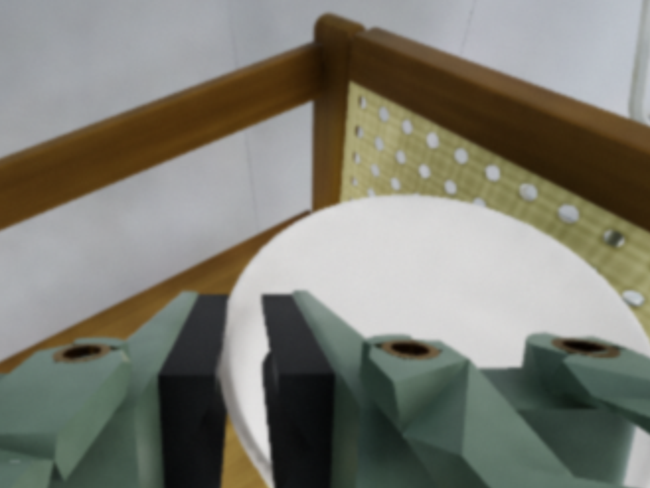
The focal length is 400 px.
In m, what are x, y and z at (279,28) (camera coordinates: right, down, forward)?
(-0.040, -0.139, 0.289)

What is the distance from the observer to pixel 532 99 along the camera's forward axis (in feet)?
0.443

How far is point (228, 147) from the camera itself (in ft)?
1.017

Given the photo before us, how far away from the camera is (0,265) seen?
23.2 centimetres

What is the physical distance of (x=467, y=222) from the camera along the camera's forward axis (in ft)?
0.373

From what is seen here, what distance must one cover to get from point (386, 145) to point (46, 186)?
13.9 cm

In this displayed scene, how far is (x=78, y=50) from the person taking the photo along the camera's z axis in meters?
0.210

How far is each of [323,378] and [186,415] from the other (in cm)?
1.9

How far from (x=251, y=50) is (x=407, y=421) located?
11.49 inches

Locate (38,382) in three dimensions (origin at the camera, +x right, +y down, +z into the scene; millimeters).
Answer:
(-26, 13, 30)

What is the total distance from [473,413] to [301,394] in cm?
2.5

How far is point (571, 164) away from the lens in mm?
130

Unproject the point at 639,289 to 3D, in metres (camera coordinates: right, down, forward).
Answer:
(0.083, 0.016, 0.131)

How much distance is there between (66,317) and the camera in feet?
0.940

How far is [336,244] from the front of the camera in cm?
11.9

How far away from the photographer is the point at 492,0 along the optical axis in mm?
423
